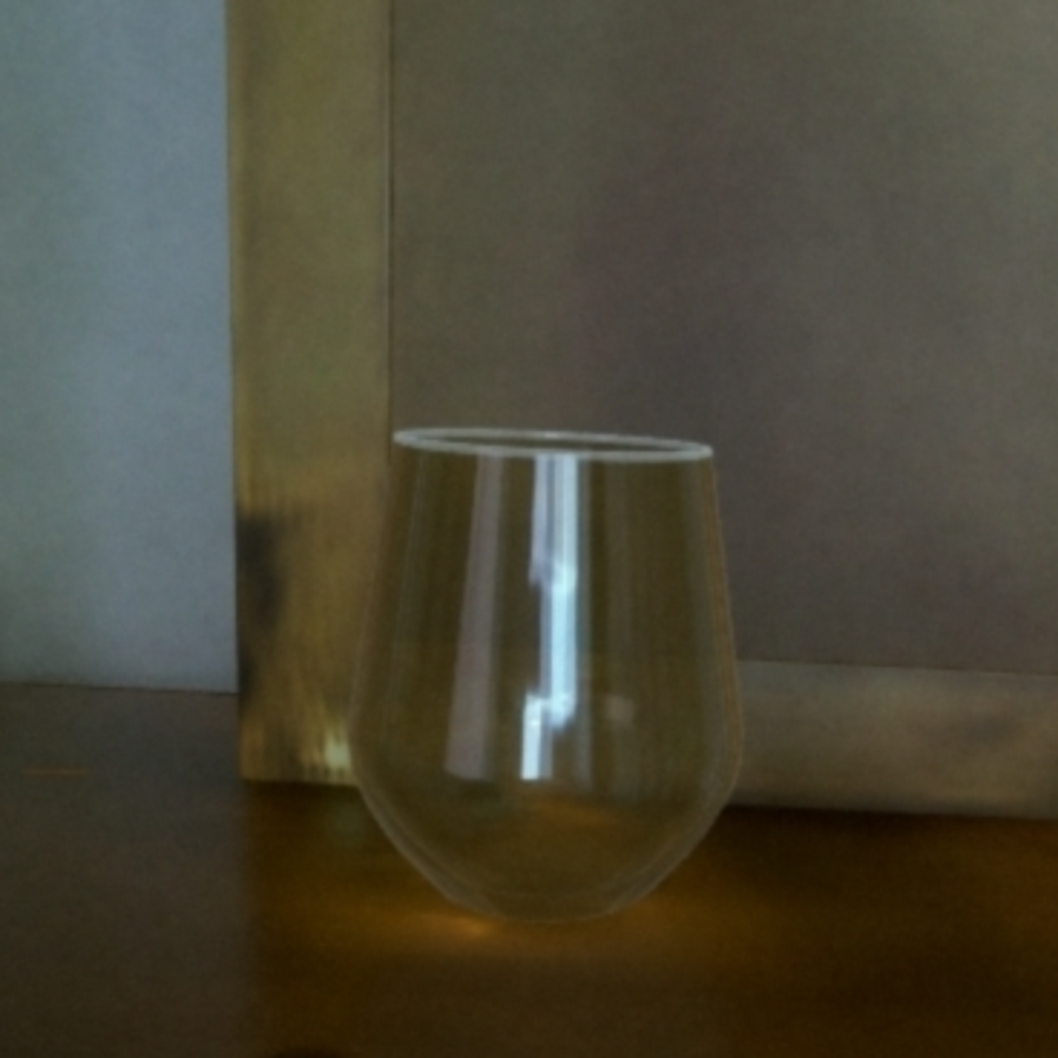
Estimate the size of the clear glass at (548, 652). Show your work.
Actual span ≈ 12.4 cm
Edge pixels: (538, 922), (558, 431)
Span in the image = √((558 − 538)² + (922 − 431)²) = 491 px
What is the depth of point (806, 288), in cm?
34.5
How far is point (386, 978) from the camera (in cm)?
25.9
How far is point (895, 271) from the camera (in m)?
0.34
